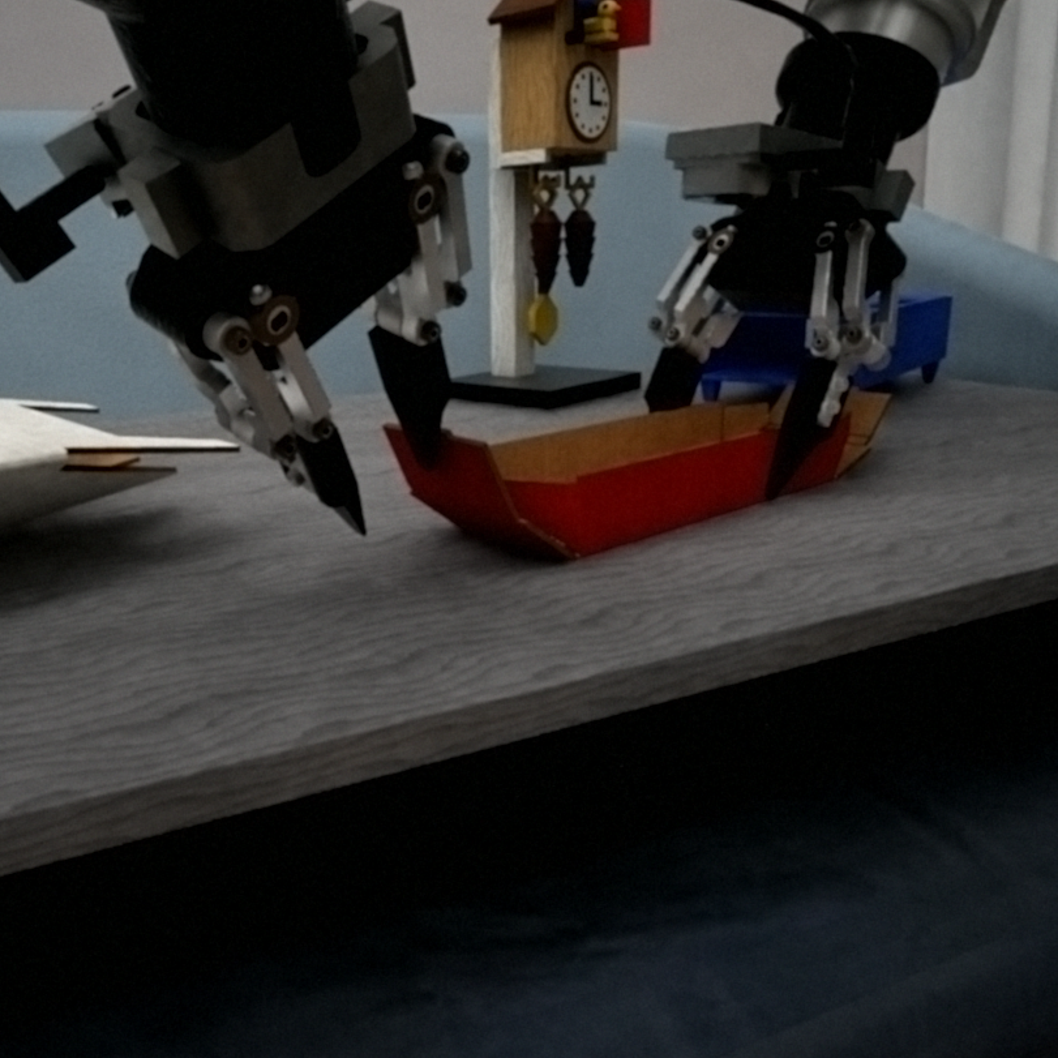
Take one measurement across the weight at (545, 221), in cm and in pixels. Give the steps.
Physical size ≈ 7.4 cm
Endpoints: (545, 174), (545, 290)
Size in the image = 290 - 174 = 116 px
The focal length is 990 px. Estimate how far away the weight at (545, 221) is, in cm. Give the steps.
Distance from the camera = focal length * physical size / size in the image = 990 * 7.4 / 116 = 63.2 cm
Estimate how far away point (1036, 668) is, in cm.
48.4
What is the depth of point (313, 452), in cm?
28.1
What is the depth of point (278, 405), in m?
0.250
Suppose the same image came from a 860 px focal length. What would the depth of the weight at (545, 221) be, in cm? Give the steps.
Distance from the camera = focal length * physical size / size in the image = 860 * 7.4 / 116 = 54.9 cm
